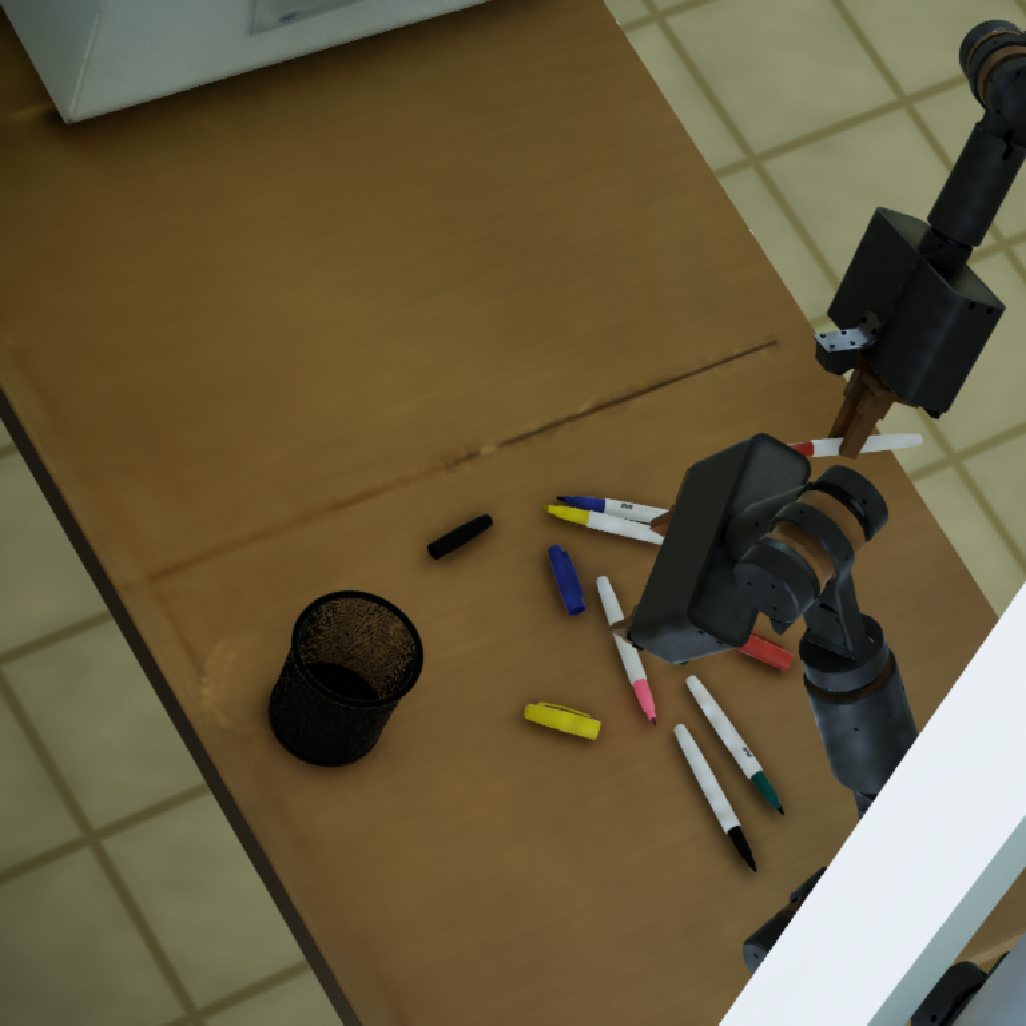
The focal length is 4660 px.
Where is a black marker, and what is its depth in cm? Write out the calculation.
Pixel: (730, 824)
Edges: (678, 725), (755, 872)
Span in the image = √((755 - 678)² + (872 - 725)²) = 166 px
True span ≈ 12.2 cm
Distance = focal length · true span / span in the image = 4660 · 12.2 / 166 = 342.5 cm
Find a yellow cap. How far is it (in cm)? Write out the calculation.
Pixel: (573, 727)
Edges: (526, 707), (599, 729)
Span in the image = √((599 - 526)² + (729 - 707)²) = 76 px
True span ≈ 5.4 cm
Distance = focal length · true span / span in the image = 4660 · 5.4 / 76 = 331.1 cm
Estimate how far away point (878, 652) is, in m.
2.962
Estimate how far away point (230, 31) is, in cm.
341.4
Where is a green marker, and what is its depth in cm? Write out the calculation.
Pixel: (715, 711)
Edges: (689, 676), (783, 814)
Span in the image = √((783 - 689)² + (814 - 676)²) = 167 px
True span ≈ 12.2 cm
Distance = focal length · true span / span in the image = 4660 · 12.2 / 167 = 340.4 cm
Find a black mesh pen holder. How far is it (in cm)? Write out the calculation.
Pixel: (305, 706)
Edges: (289, 752), (389, 601)
Span in the image = √((389 - 289)² + (752 - 601)²) = 181 px
True span ≈ 13.2 cm
Distance = focal length · true span / span in the image = 4660 · 13.2 / 181 = 339.8 cm
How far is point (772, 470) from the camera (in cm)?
306.5
